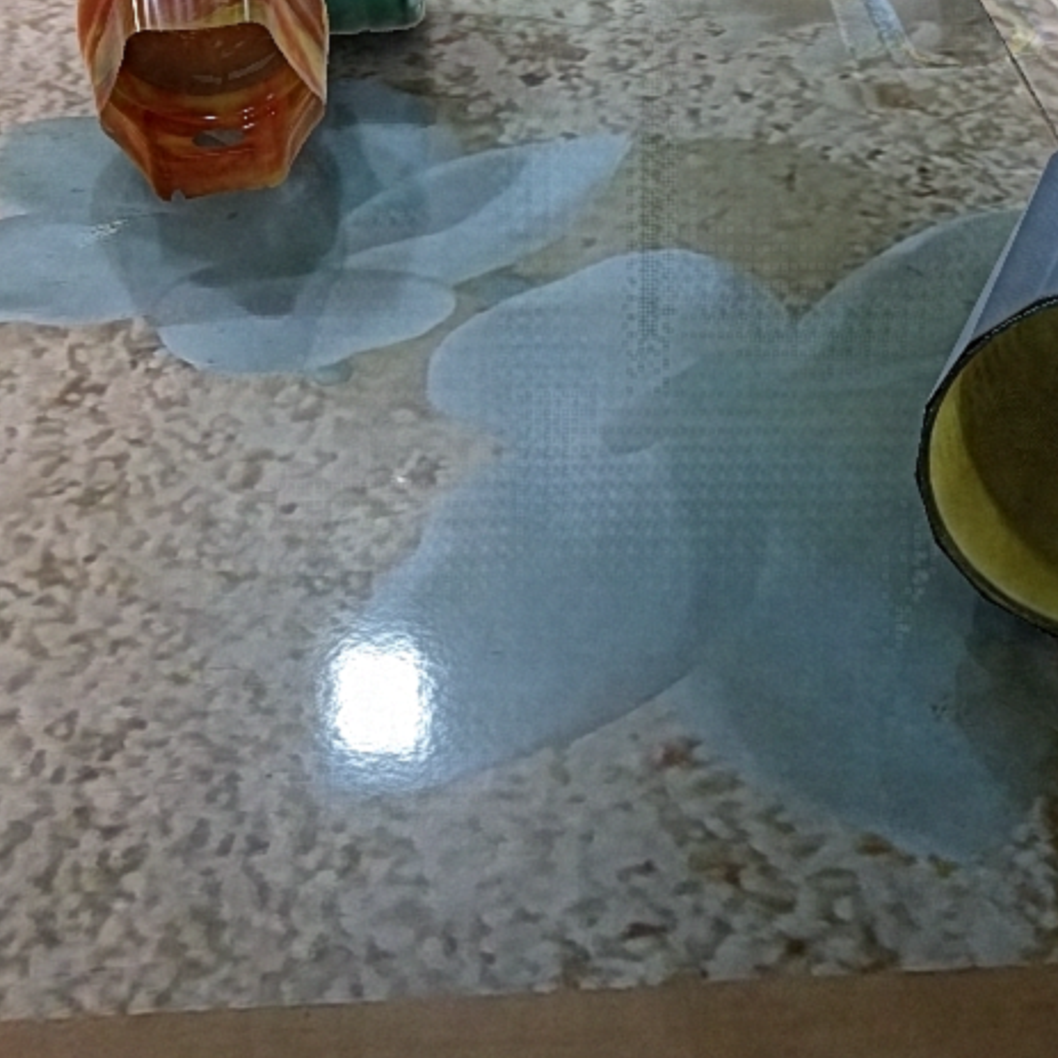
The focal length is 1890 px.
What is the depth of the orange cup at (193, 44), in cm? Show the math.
Real size ≈ 6.7 cm
Edge pixels: (82, 59), (328, 26)
Size in the image = √((328 − 82)² + (59 − 26)²) = 248 px
Depth = focal length × real size ÷ size in the image = 1890 × 6.7 ÷ 248 = 51.1 cm
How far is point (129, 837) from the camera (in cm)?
34.4
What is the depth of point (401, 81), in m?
0.566
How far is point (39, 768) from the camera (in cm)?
35.8
